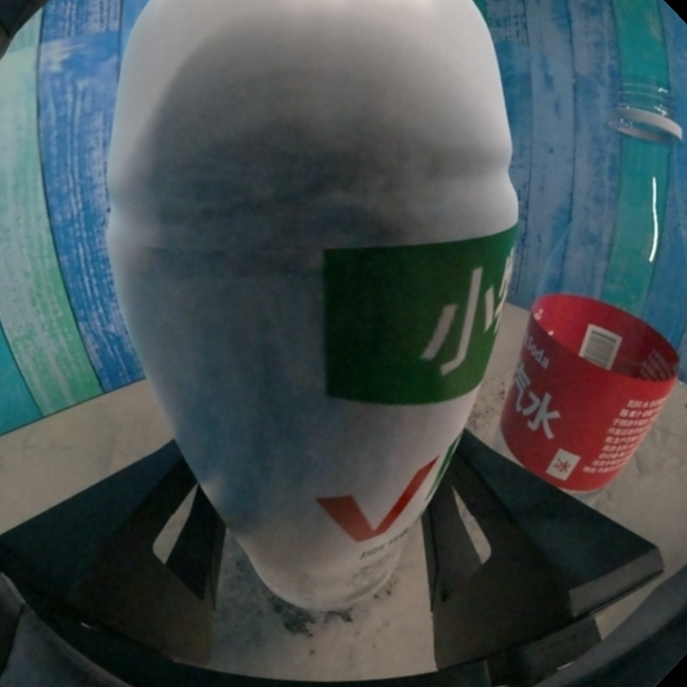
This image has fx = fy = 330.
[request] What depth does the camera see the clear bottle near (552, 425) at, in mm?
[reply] 100 millimeters, roughly.
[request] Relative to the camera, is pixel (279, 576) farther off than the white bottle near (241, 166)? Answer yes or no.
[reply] Yes
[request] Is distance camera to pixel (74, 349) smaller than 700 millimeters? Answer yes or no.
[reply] Yes
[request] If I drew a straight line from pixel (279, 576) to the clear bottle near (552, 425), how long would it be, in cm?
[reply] I'd say 10.2 centimeters.
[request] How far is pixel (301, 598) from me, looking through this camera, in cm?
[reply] Pixel (301, 598) sits about 8.7 centimeters away.
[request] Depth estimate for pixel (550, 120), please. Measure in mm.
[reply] Depth: 377 millimeters.
